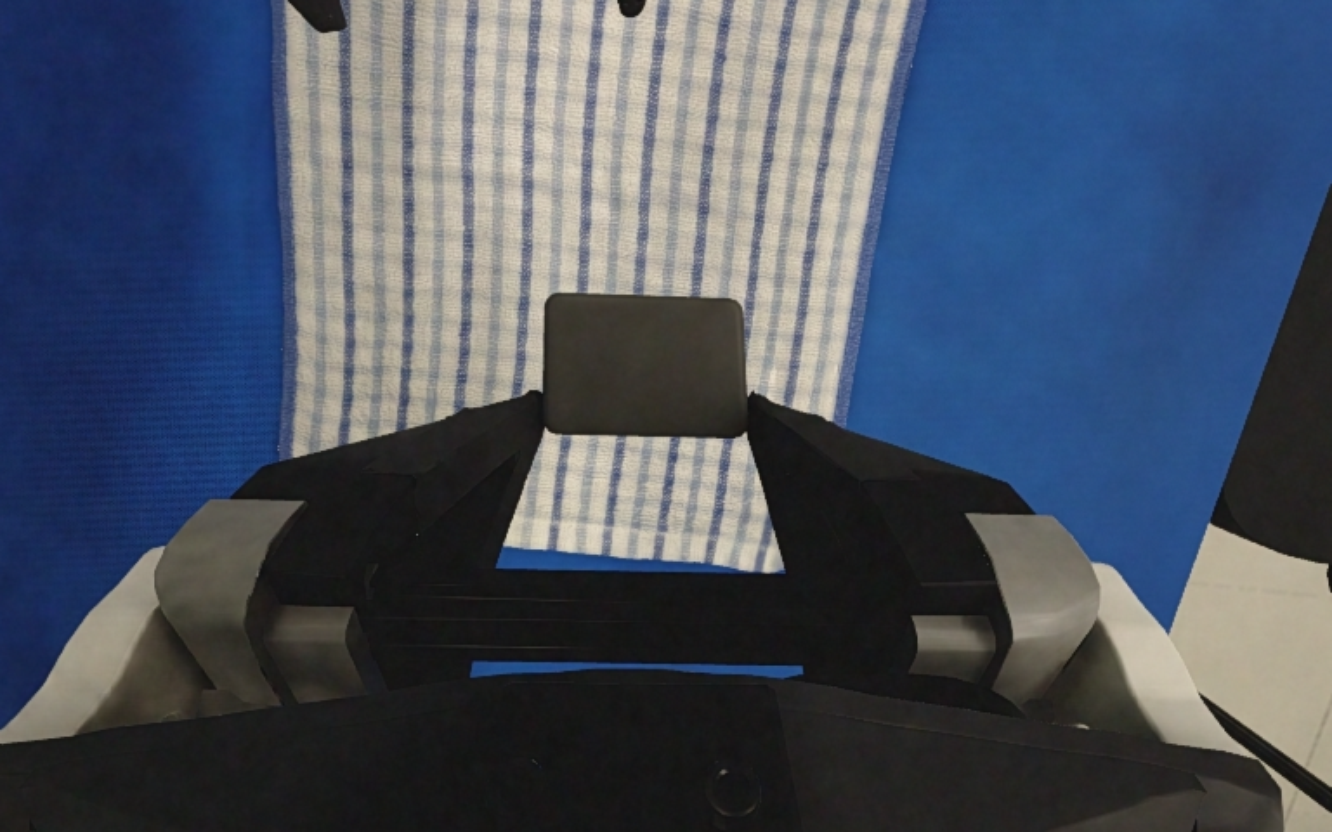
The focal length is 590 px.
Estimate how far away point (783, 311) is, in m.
0.283
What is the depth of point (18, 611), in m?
0.306
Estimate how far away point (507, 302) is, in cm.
27.9
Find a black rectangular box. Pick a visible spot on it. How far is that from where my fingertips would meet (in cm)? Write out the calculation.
Where the fingertips would meet: at (646, 406), depth: about 16.3 cm
Black rectangular box: at (651, 373), depth: about 15.6 cm
Forward = object depth - fingertip depth = 15.6 - 16.3 = -0.7 cm
Right of the fingertips: about 0.2 cm
Down from the fingertips: about -0.9 cm
Straight-line distance = sqrt(forward^2 + right^2 + down^2) = sqrt((-0.7)^2 + 0.2^2 + (-0.9)^2) = 1.2 cm
